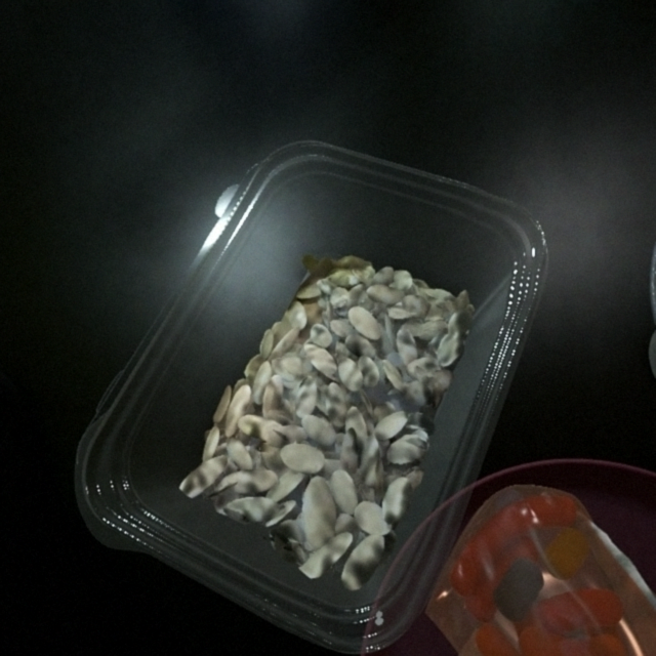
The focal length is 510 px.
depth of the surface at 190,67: 0.353 m
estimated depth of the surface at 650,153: 0.291 m
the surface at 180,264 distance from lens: 0.297 m
